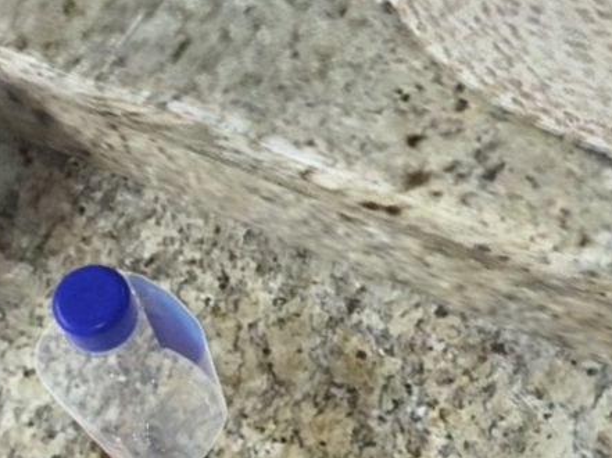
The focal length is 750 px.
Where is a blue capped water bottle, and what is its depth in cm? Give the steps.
Pixel: (185, 412)
Endpoints: (84, 430), (199, 322)
Span in the image = √((199 − 84)² + (430 − 322)²) = 158 px
True span ≈ 6.7 cm
Depth = focal length × true span ÷ span in the image = 750 × 6.7 ÷ 158 = 31.8 cm
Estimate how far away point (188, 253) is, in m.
0.493
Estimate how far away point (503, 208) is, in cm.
37.4
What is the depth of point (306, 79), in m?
0.413
